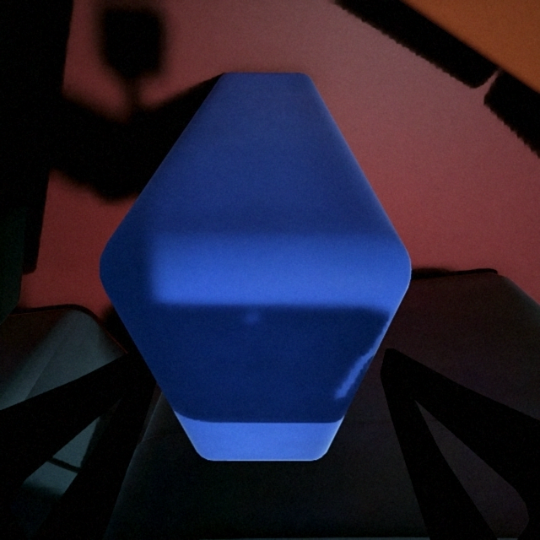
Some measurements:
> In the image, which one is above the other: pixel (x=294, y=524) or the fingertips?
The fingertips
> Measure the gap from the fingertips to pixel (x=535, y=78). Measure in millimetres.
234 mm
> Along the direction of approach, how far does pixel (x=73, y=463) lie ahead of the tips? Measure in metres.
0.122 m
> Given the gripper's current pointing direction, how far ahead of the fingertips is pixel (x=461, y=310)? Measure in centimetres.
18.2 cm
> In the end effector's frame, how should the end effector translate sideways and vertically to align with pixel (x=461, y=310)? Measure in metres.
Right 0.210 m / down 0.090 m
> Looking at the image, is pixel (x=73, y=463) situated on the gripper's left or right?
Left
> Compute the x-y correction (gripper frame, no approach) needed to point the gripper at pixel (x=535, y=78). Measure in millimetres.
Right 164 mm / up 115 mm
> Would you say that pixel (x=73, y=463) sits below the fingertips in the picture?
Yes
